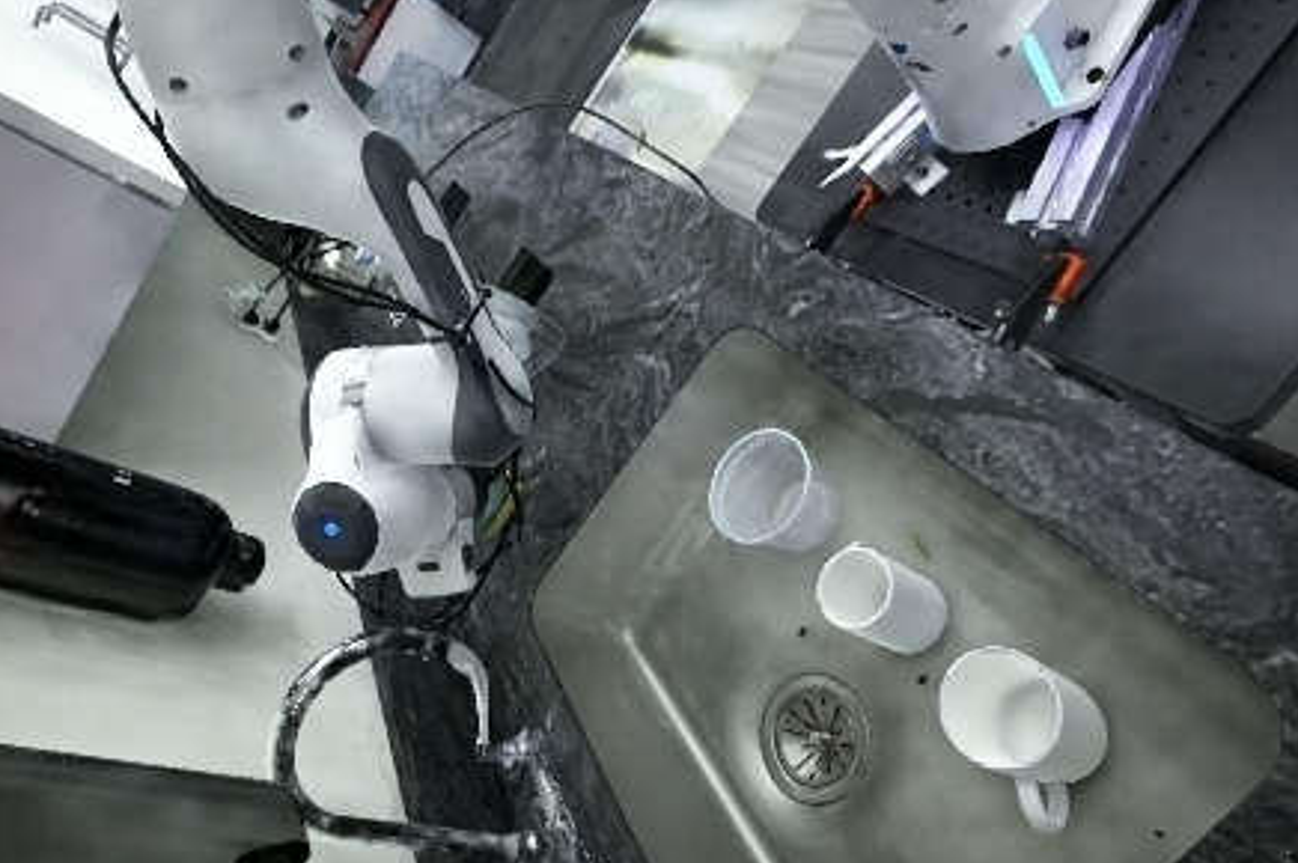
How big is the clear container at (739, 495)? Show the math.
Actual span ≈ 12.7 cm
Edge pixels: (726, 452), (818, 544)
Span in the image = sqrt((818 - 726)^2 + (544 - 452)^2) = 130 px
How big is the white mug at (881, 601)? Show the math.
Actual span ≈ 10.5 cm
Edge pixels: (824, 568), (939, 636)
Span in the image = sqrt((939 - 824)^2 + (636 - 568)^2) = 134 px
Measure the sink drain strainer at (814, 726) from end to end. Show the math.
Actual span ≈ 8.1 cm
Edge pixels: (814, 690), (814, 784)
Span in the image = 784 - 690 = 94 px
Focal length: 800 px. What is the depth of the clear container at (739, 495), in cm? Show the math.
Distance from the camera = focal length * actual span / span in the image = 800 * 12.7 / 130 = 78.2 cm
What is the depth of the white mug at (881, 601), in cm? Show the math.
Distance from the camera = focal length * actual span / span in the image = 800 * 10.5 / 134 = 62.7 cm
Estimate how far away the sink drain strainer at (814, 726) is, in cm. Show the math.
Distance from the camera = focal length * actual span / span in the image = 800 * 8.1 / 94 = 68.9 cm
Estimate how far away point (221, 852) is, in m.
0.356
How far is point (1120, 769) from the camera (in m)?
0.542
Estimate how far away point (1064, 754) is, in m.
0.511
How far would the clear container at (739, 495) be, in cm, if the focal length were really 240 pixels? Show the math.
Distance from the camera = focal length * actual span / span in the image = 240 * 12.7 / 130 = 23.4 cm
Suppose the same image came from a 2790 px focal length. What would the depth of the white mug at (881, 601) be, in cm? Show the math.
Distance from the camera = focal length * actual span / span in the image = 2790 * 10.5 / 134 = 218.6 cm
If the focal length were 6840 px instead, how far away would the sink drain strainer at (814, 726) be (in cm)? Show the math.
Distance from the camera = focal length * actual span / span in the image = 6840 * 8.1 / 94 = 589.4 cm
